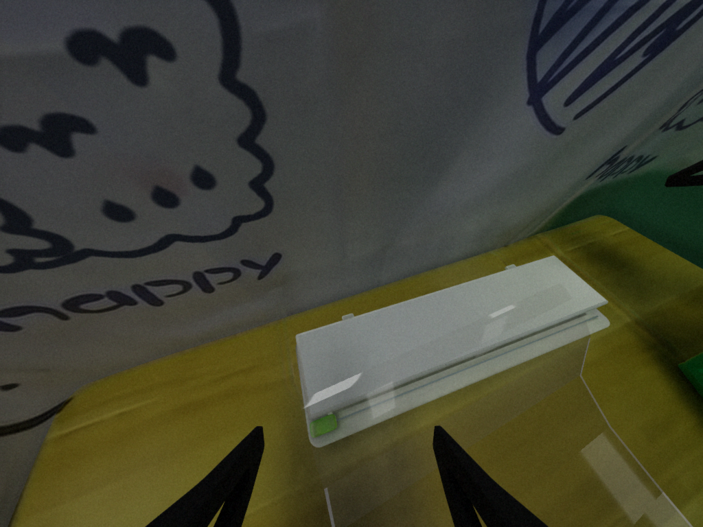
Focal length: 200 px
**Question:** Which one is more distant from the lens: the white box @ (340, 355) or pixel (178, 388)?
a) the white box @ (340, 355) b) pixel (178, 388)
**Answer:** b

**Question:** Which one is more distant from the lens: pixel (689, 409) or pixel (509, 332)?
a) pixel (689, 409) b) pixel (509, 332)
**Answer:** a

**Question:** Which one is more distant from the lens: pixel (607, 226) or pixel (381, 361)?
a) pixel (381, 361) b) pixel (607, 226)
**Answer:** b

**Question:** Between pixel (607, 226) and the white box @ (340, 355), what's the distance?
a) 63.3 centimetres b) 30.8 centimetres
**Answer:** a

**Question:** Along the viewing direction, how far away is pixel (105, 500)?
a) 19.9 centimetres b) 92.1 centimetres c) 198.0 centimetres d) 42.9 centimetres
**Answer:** a

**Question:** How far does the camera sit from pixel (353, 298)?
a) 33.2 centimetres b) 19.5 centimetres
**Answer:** a

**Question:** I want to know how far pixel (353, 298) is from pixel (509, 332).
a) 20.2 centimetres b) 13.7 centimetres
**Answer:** a

